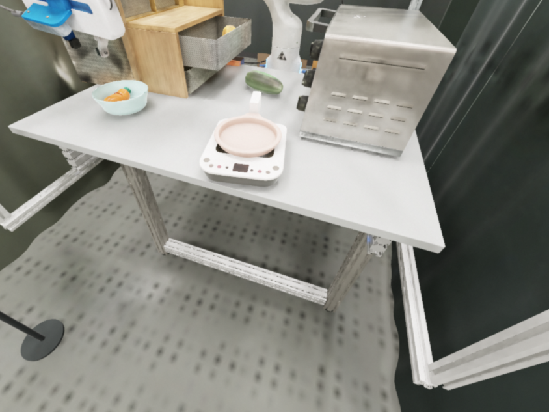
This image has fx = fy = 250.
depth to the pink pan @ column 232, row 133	0.483 meters
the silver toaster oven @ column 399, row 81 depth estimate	0.414 meters
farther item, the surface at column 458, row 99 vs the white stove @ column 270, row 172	the surface at column 458, row 99
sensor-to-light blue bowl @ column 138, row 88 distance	0.592 meters
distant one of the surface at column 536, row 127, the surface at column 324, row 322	the surface at column 324, row 322
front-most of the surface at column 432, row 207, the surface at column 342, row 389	the surface at column 432, row 207
